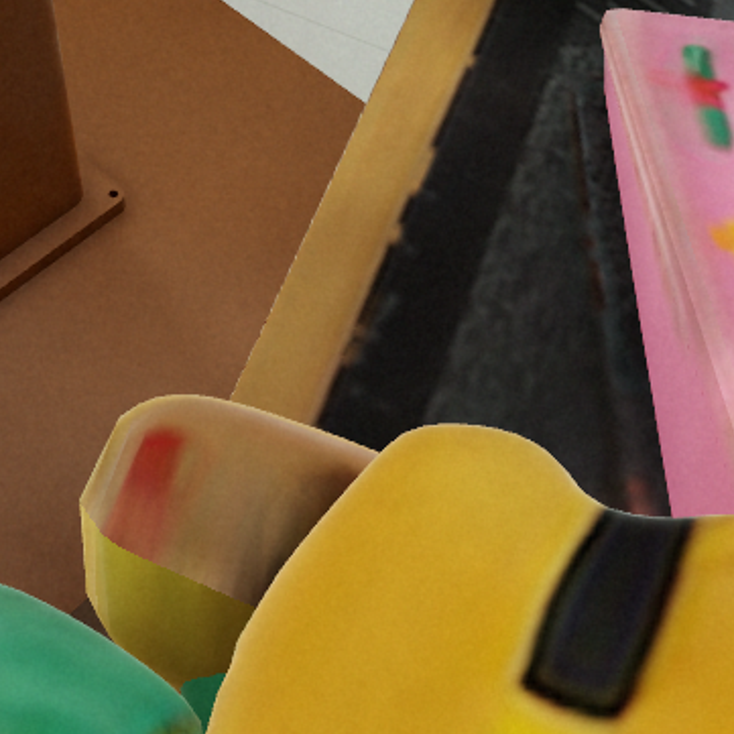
| distance camera to the point at (x=230, y=106) | 0.966 meters. |
| the point at (x=480, y=537) camera depth | 0.162 meters. |
| closer one (the point at (x=129, y=588), the point at (x=57, y=224)) | The point at (x=129, y=588). |
